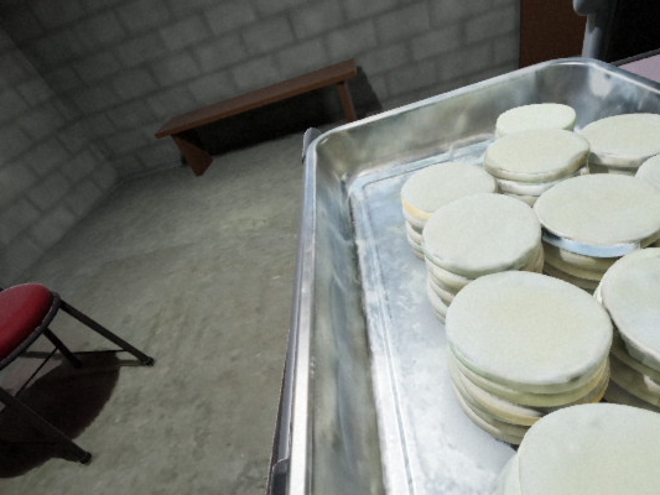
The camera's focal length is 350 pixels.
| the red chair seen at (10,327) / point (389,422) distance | 124.9 centimetres |
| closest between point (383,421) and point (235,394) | Point (383,421) |
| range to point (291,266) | 163.4 centimetres |
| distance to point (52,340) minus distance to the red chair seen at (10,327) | 39.7 centimetres |
